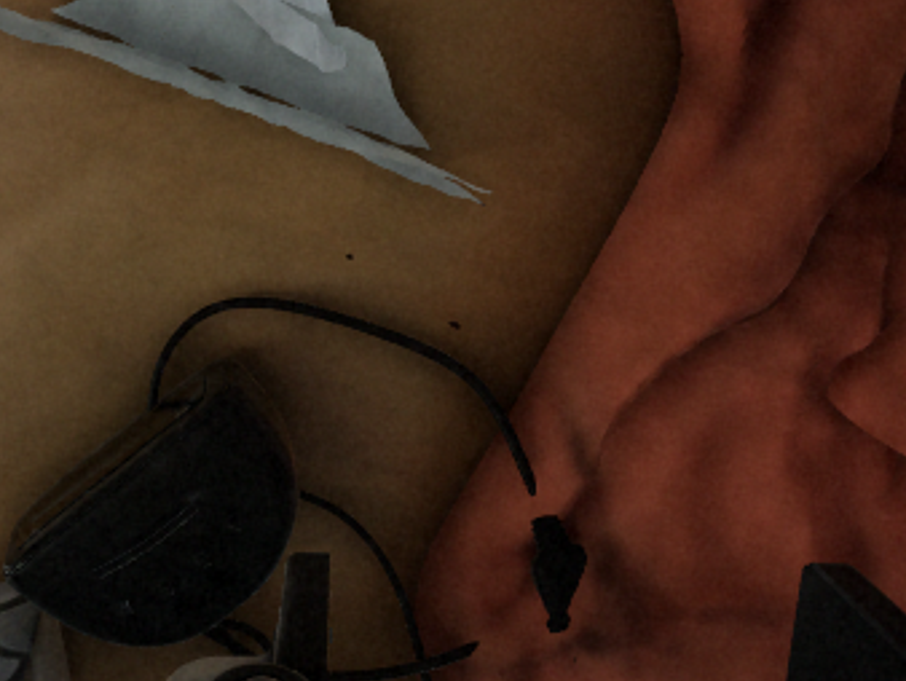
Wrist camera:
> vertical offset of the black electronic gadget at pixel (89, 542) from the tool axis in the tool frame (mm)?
56 down
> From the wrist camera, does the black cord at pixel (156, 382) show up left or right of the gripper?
left
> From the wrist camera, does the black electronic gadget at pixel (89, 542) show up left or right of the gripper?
left
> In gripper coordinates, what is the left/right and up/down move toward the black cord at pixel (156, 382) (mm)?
94 left, 14 down
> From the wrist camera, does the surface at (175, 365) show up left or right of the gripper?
left
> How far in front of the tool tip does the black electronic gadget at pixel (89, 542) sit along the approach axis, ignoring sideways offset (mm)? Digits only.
152
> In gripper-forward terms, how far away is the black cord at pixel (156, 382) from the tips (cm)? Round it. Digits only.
19
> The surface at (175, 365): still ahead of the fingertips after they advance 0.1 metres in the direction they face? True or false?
True.
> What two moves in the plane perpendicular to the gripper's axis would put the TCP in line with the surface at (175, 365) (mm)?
89 left, 10 down
